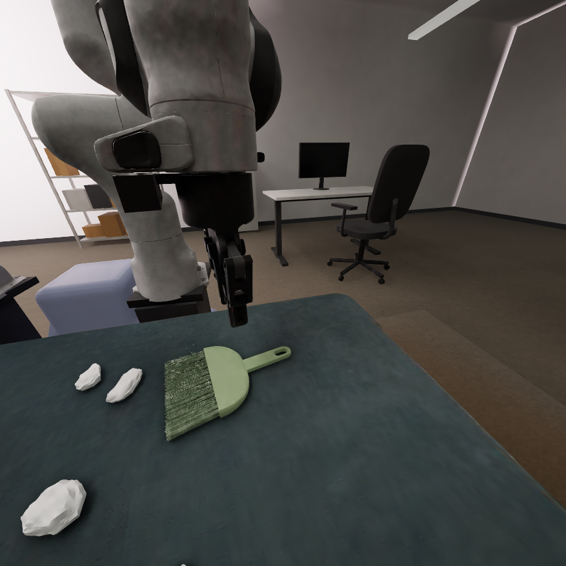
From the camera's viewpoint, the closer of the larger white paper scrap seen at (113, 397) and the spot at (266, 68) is the spot at (266, 68).
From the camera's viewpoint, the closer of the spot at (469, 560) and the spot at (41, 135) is the spot at (469, 560).
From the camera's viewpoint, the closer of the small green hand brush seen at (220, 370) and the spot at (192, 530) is the spot at (192, 530).
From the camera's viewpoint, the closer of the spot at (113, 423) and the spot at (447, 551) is the spot at (447, 551).
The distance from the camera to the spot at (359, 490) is 8 inches.
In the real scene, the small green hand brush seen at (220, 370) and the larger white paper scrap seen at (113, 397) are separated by 6 inches, point to point.
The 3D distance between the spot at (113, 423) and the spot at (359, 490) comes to 12 inches.
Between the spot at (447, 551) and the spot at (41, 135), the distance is 28 inches.
